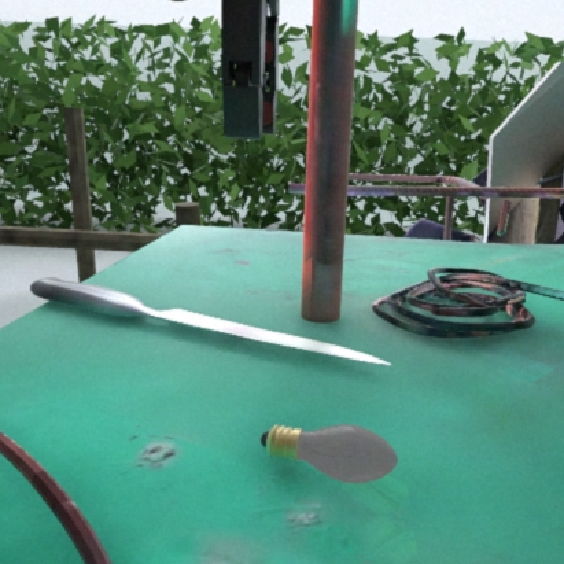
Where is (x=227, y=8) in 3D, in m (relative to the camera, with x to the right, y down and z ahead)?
(-0.054, -0.272, 0.527)

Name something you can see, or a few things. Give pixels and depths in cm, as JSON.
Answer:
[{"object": "silver steel knife", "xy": [96, 301], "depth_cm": 34.7}, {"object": "small light bulb", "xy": [347, 445], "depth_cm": 18.3}]

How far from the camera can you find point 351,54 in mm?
311

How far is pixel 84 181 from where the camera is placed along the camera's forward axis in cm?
113.0

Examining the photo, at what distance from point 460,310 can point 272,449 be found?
176mm

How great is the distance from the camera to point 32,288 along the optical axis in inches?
14.79

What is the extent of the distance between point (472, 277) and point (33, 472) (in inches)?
12.37

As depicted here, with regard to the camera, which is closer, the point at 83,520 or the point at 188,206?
the point at 83,520

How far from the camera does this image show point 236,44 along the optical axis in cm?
53.5

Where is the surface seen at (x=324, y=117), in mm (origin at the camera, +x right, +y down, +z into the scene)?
(26, -100, 316)

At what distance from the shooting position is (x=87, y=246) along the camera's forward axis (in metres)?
1.091

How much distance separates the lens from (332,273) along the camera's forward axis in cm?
33.9

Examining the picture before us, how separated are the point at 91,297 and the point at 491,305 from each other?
10.24 inches

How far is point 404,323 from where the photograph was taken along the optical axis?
0.334 metres

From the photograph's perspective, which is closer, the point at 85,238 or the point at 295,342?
the point at 295,342

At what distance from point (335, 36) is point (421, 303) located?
172 millimetres

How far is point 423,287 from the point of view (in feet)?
1.230

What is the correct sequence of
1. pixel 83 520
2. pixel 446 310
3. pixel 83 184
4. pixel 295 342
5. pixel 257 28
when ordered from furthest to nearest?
pixel 83 184 → pixel 257 28 → pixel 446 310 → pixel 295 342 → pixel 83 520
